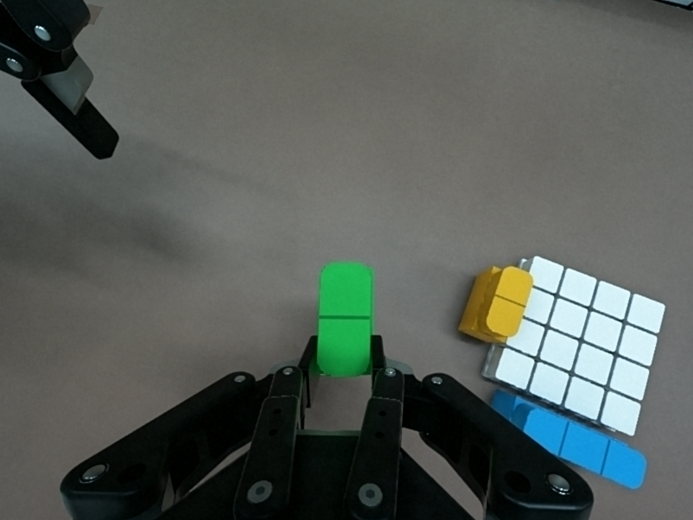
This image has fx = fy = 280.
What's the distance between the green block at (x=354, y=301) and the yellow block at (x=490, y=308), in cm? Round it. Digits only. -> 14
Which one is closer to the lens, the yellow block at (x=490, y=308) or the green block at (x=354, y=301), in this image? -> green block
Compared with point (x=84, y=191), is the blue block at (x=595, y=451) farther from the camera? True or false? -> False
